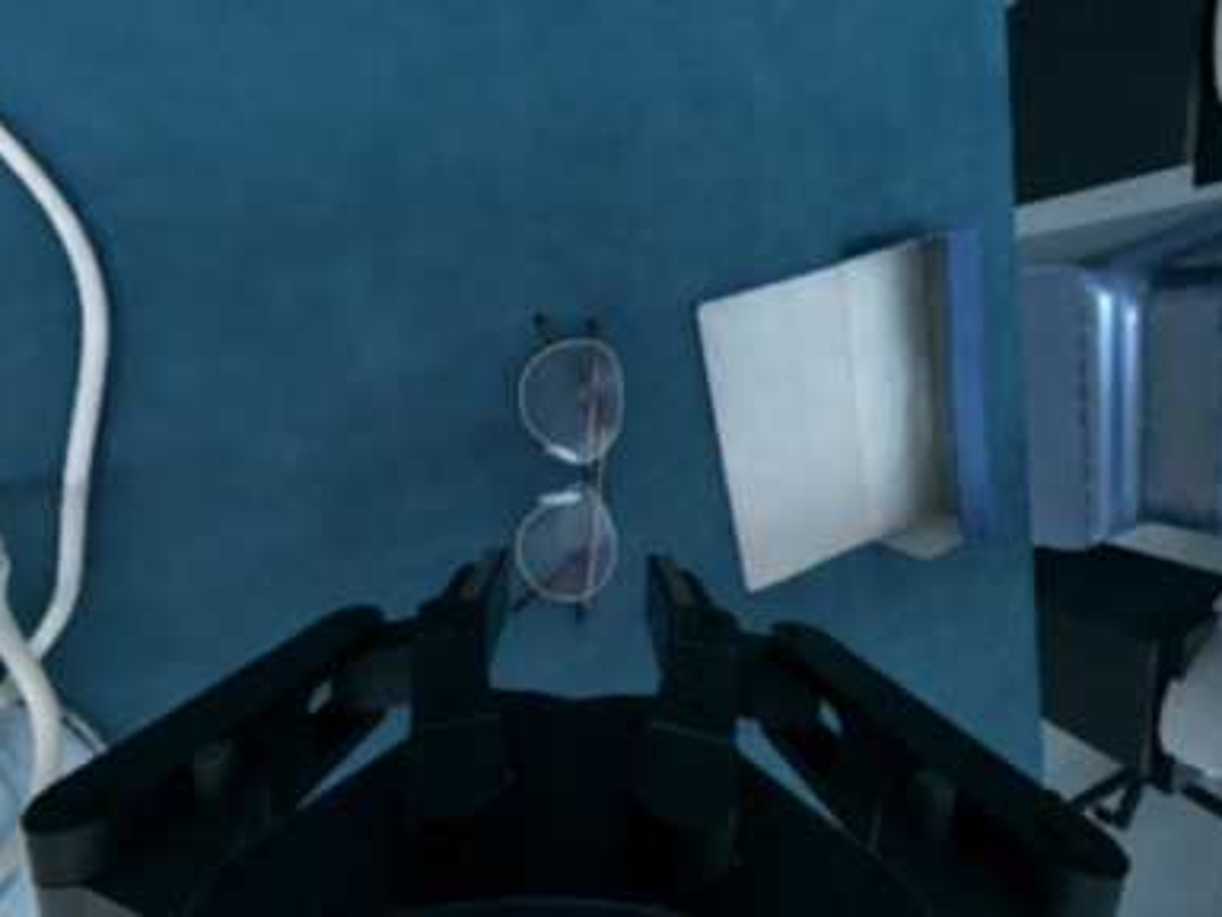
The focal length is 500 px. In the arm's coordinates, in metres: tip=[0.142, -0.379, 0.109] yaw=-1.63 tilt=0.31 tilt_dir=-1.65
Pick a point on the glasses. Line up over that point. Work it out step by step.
Glasses: at (568, 549)
Spot straight below the gripper: (528, 515)
Error right in the picture ≈ 0.016 m
Error up in the picture ≈ -0.013 m
Picture right, in the arm's axes = (cos(yaw), sin(yaw)) = (cos(-1.63), sin(-1.63)) = (-0.059, -0.998)
Picture up, in the arm's axes = (-sin(yaw), cos(yaw)) = (0.998, -0.059)
Move = error right × picture right + error up × picture up = 0.016 × (-0.059, -0.998) + (-0.013) × (0.998, -0.059) = (-0.014, -0.015) m
New position = tip + move = (0.142, -0.379) + (-0.014, -0.015) = (0.128, -0.394) m
Distance to move = √((-0.014)² + (-0.015)²) = 0.021 m
Lined up already (within 0.02 m)? 0.021 ≥ 0.02, so no
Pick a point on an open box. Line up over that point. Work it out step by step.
Open box: at (809, 428)
Spot straight below the gripper: (528, 515)
Error right in the picture ≈ 0.150 m
Error up in the picture ≈ 0.038 m
Picture right, in the arm's axes = (cos(yaw), sin(yaw)) = (cos(-1.63), sin(-1.63)) = (-0.059, -0.998)
Picture up, in the arm's axes = (-sin(yaw), cos(yaw)) = (0.998, -0.059)
Move = error right × picture right + error up × picture up = 0.150 × (-0.059, -0.998) + 0.038 × (0.998, -0.059) = (0.029, -0.152) m
New position = tip + move = (0.142, -0.379) + (0.029, -0.152) = (0.171, -0.531) m
Distance to move = √(0.029² + (-0.152)²) = 0.155 m
Lined up already (within 0.02 m)? 0.155 ≥ 0.02, so no
